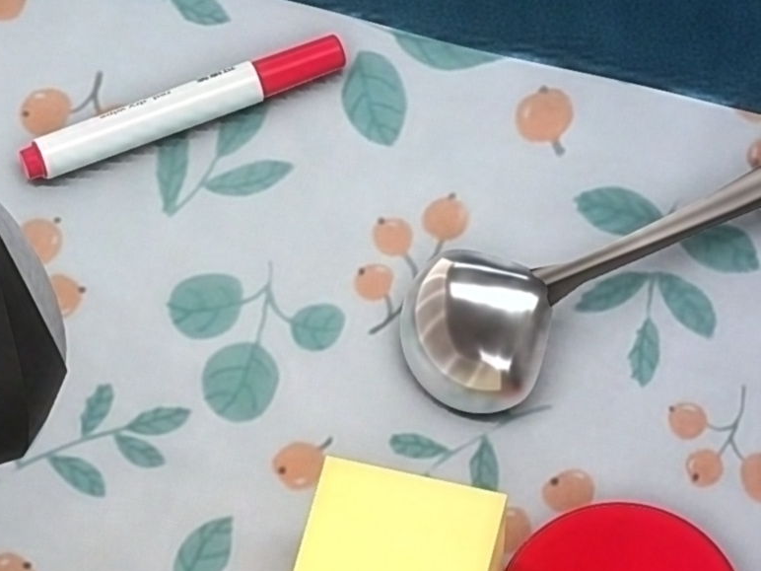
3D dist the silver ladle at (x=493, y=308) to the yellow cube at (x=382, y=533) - 0.4 ft.
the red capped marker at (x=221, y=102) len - 0.3 ft.
